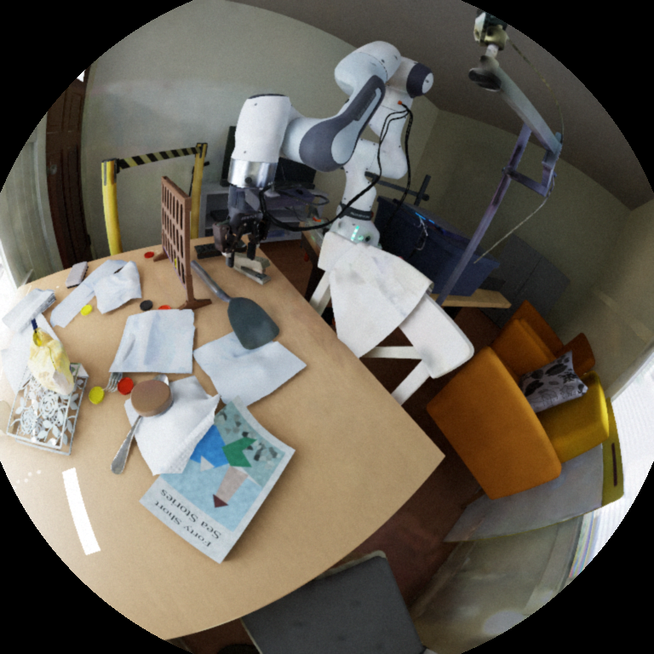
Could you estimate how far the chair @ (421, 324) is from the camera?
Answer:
It's about 0.459 m away.
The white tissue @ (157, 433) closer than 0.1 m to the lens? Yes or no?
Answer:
no
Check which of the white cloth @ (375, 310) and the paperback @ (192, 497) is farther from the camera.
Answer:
Probably the white cloth.
